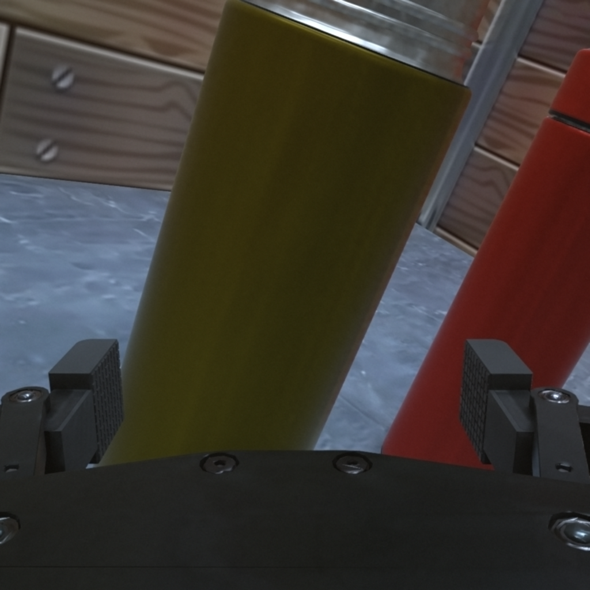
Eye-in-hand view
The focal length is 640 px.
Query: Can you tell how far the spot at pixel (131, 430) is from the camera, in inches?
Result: ~7.2in
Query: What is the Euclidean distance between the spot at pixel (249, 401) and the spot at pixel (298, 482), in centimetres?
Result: ~9.4cm
